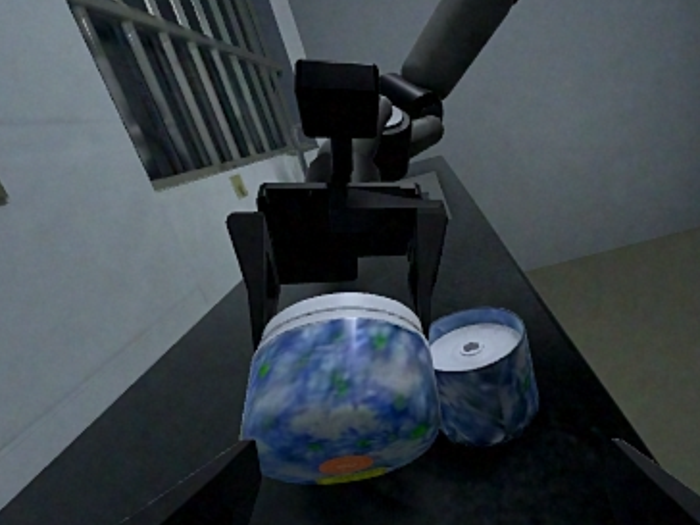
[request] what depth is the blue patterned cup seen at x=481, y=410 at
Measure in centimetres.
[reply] about 27.9 cm
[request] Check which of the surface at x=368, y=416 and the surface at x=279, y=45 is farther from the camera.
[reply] the surface at x=279, y=45
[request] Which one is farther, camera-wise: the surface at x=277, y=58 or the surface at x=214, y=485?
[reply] the surface at x=277, y=58
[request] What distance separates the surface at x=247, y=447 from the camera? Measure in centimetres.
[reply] about 10.9 cm
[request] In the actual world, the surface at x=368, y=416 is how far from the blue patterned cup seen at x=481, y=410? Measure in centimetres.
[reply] about 15.4 cm
